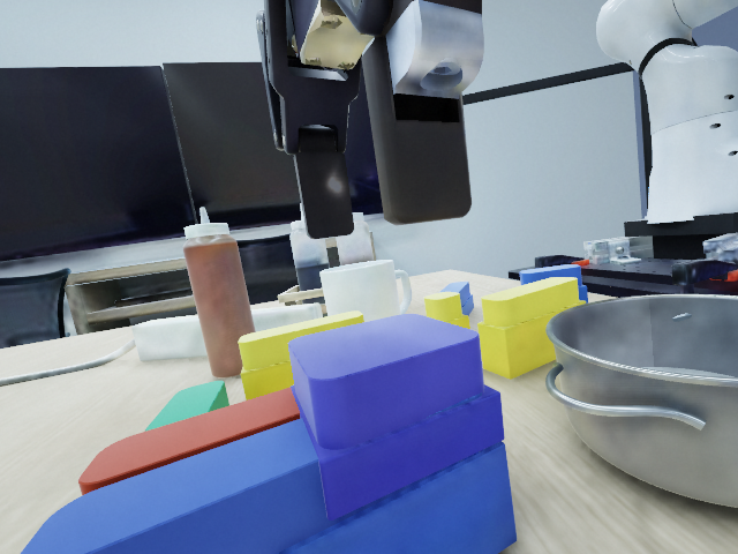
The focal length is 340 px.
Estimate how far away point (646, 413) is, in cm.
11.8
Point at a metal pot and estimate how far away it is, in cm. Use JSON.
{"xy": [668, 424], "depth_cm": 12.2}
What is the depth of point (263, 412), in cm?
12.5
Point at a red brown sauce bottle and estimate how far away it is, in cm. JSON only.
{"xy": [230, 302], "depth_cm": 33.9}
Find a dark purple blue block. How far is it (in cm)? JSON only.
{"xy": [384, 412], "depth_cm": 10.0}
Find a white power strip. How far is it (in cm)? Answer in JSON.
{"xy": [155, 338], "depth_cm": 44.2}
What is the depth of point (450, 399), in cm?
11.0
